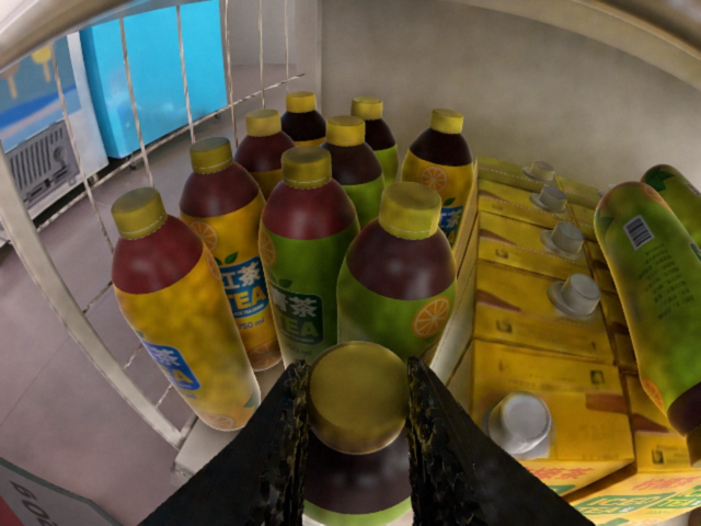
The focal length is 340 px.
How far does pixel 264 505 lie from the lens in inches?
1.64

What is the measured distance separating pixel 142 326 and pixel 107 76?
3.624 ft

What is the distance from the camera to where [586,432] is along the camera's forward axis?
11.9 cm

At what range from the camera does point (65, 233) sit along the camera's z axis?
0.743m

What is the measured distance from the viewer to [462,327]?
19.7cm

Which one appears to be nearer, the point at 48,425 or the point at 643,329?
the point at 643,329

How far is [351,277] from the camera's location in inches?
7.17

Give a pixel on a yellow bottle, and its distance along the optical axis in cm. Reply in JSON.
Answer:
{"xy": [185, 345], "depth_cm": 19.4}

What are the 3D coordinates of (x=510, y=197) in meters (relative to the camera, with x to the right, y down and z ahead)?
(0.143, -0.058, 0.275)

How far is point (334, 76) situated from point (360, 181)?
0.745 ft

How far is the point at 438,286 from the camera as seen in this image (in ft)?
0.561

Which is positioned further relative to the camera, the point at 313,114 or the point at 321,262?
the point at 313,114

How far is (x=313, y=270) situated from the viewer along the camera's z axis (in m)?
0.213

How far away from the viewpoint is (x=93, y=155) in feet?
2.815

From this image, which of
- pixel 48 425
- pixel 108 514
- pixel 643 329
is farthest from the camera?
pixel 48 425

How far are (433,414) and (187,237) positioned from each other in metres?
0.171

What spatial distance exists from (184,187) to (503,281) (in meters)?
0.227

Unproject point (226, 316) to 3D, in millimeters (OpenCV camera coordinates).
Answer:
(-86, 37, 222)
